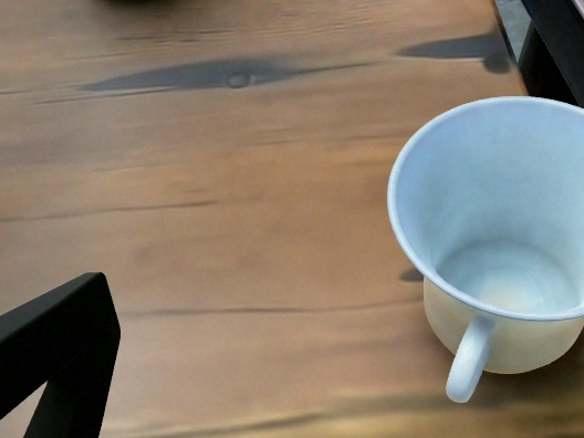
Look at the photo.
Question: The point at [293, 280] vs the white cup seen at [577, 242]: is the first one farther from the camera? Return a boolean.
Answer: True

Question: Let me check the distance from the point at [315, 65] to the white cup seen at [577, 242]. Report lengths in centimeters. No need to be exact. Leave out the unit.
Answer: 18

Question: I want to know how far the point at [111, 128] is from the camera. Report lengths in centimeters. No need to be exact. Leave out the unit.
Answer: 37

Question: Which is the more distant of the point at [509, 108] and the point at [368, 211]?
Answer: point at [368, 211]

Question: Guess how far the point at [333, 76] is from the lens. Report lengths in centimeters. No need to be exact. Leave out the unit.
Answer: 37

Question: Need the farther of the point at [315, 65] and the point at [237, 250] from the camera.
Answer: point at [315, 65]

